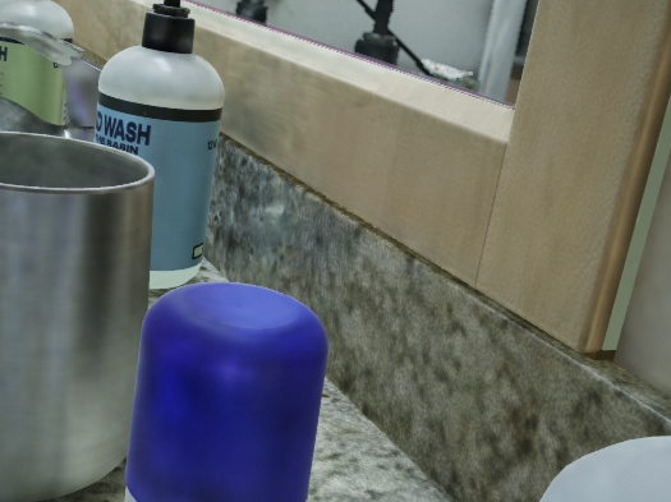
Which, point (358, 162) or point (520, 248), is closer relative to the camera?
point (520, 248)

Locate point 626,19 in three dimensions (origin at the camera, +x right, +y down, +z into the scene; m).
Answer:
(0.087, -0.070, 0.288)

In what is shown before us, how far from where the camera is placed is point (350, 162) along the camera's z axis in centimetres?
43.2

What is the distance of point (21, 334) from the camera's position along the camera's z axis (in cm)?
28.3

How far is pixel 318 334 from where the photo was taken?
176 millimetres

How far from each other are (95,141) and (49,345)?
24.3cm

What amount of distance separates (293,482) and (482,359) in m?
0.181

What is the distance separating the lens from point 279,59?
498mm

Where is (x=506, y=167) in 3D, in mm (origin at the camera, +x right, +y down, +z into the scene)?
(60, -29, 337)

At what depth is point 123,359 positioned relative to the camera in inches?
12.19

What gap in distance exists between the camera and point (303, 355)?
16.9 cm

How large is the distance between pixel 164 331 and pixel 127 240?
0.136 meters

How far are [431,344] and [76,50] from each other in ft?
1.138

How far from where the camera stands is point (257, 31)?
541mm

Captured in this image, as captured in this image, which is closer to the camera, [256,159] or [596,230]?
[596,230]

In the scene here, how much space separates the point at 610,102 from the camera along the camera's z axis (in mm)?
294

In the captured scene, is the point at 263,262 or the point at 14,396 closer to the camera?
the point at 14,396
